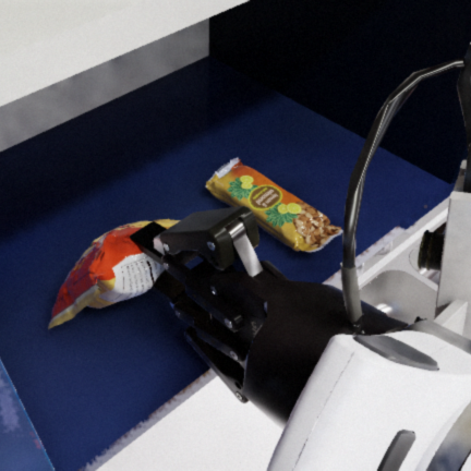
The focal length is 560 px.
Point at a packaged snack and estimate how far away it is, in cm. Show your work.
Location: (299, 222)
Endpoints: (261, 227), (285, 190)
Apparent size = sqrt((285 - 261)^2 + (227 - 190)^2) = 44 px
Real size ≈ 3.9 cm
Depth = focal length * real size / apparent size = 560 * 3.9 / 44 = 49.6 cm
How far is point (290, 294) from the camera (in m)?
0.270
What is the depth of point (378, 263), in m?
1.283
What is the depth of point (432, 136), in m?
0.504
